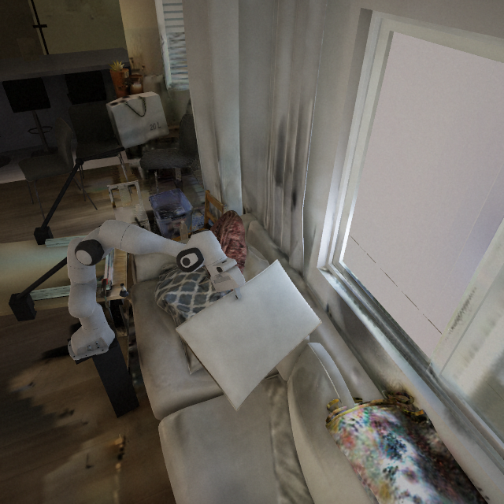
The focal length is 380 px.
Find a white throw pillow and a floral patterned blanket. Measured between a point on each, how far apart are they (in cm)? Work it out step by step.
White throw pillow: at (222, 343), depth ≈ 133.8 cm
Floral patterned blanket: at (412, 461), depth ≈ 137.2 cm
Offset across the image ≈ 81.5 cm
Depth offset = 137.2 − 133.8 = 3.4 cm
Total distance = √(offset across the image² + depth offset²) = √(81.5² + 3.4²) = 81.6 cm
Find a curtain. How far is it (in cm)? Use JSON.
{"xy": [287, 102], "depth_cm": 189.0}
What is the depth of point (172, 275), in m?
2.406
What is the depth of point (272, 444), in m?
1.801
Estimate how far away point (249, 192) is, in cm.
257.9
